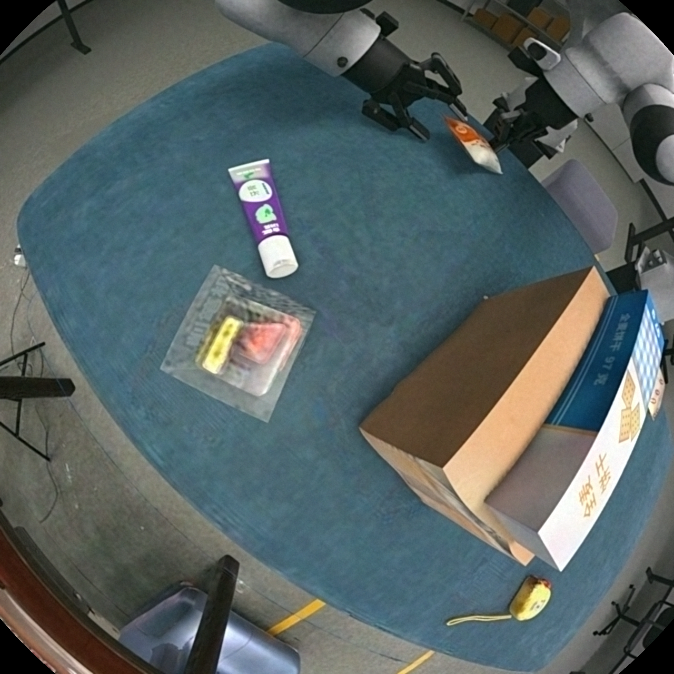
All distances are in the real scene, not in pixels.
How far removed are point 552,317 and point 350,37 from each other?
0.325m

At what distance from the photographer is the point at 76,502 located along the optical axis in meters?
0.791

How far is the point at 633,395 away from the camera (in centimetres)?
12.6

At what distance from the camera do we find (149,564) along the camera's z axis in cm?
81.1

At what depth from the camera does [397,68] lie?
24.0cm

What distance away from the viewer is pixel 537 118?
0.279 m

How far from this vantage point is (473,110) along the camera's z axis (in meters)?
1.464

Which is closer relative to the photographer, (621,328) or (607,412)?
(607,412)

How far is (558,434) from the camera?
139mm

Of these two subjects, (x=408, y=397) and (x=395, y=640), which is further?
(x=395, y=640)

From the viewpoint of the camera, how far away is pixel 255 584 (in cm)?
87.9

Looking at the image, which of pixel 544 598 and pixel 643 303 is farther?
pixel 544 598

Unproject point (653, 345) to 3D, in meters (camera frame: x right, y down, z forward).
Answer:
(0.244, 0.007, 0.141)

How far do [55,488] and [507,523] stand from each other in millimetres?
1560

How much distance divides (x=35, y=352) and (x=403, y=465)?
150.3 centimetres

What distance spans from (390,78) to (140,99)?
1.822 m

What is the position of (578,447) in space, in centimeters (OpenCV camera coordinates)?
(13.1, 6.0, 12.0)
